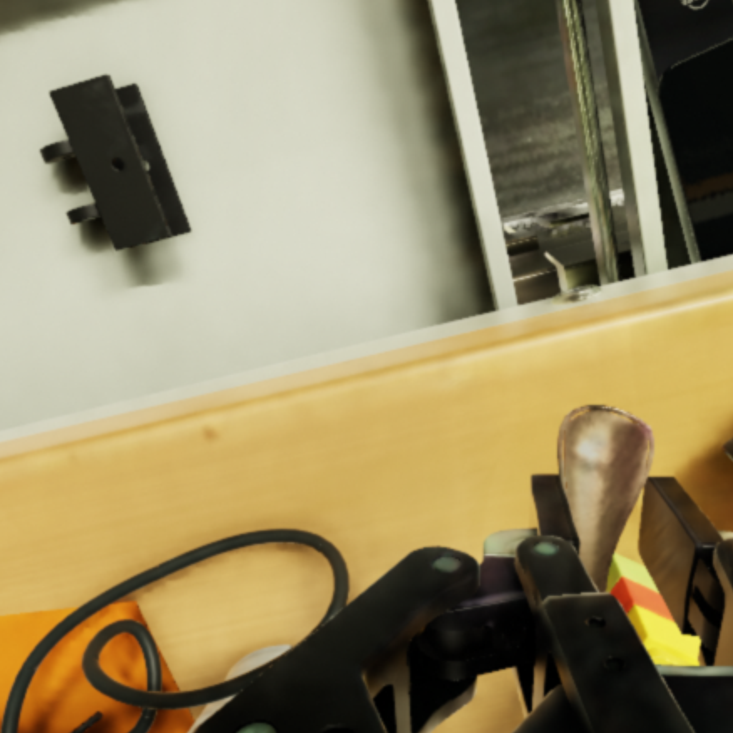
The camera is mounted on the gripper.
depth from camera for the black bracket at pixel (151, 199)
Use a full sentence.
The black bracket at pixel (151, 199) lies at roughly 0.374 meters from the camera.

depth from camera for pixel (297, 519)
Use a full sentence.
Pixel (297, 519) lies at roughly 0.275 meters from the camera.

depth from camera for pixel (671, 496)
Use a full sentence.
Pixel (671, 496) lies at roughly 0.142 meters from the camera.

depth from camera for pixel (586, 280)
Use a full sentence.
Pixel (586, 280) lies at roughly 0.398 meters from the camera.

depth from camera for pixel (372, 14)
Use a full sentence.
Pixel (372, 14) lies at roughly 0.375 meters from the camera.

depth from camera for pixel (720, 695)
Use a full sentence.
Pixel (720, 695) lies at roughly 0.080 meters from the camera.

